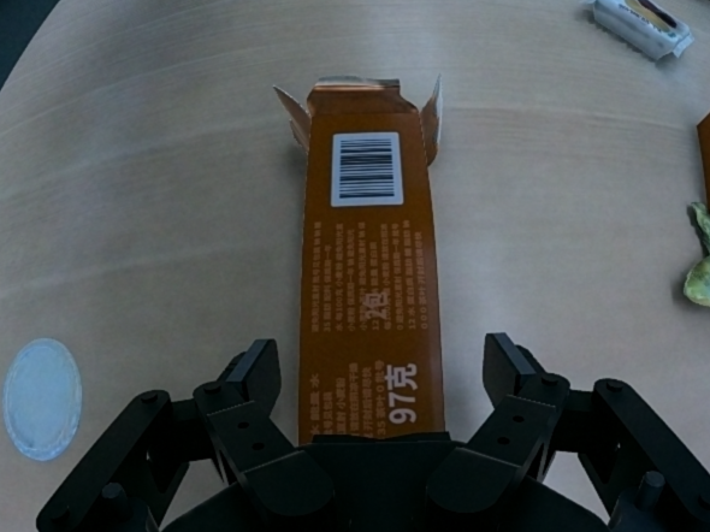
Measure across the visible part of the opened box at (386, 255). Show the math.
Real span ≈ 5.0 cm
Endpoints: (302, 261), (436, 252)
Span in the image = √((436 - 302)² + (261 - 252)²) = 134 px
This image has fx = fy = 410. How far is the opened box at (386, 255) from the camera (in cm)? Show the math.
Distance = focal length · real span / span in the image = 410 · 5.0 / 134 = 15.3 cm
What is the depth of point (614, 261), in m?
0.204
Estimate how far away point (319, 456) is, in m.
0.082
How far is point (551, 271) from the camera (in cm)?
20.3
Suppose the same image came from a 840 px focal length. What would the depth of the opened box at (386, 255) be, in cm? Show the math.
Distance = focal length · real span / span in the image = 840 · 5.0 / 134 = 31.3 cm
